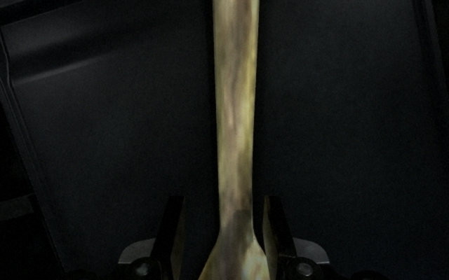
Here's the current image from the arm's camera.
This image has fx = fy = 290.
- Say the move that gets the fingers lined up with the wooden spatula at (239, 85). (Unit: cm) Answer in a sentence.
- For the TCP to aim directly at the wooden spatula at (239, 85), the required in-plane correction is 1 cm right and 5 cm up.
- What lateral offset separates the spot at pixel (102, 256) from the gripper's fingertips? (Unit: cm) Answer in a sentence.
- The lateral shift required before the jaws line up with the spot at pixel (102, 256) is 7 cm left.
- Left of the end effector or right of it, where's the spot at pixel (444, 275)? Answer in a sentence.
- Relative to my fingers, the spot at pixel (444, 275) is on my right.
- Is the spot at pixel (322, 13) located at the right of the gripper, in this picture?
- Yes
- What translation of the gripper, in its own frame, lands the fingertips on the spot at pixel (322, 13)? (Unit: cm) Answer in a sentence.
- In the end effector's own frame, reaching the spot at pixel (322, 13) takes a move of 5 cm right, 9 cm up and 5 cm forward.
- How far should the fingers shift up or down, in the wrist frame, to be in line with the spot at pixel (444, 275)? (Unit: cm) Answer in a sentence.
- Looking through the wrist camera, the vertical separation between the gripper's forward line and the spot at pixel (444, 275) is 5 cm down.
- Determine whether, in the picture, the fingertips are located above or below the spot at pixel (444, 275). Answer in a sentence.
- The fingertips appear above the spot at pixel (444, 275) in the picture.
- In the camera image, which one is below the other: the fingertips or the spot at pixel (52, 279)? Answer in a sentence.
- In the camera image, the spot at pixel (52, 279) is below the fingertips.
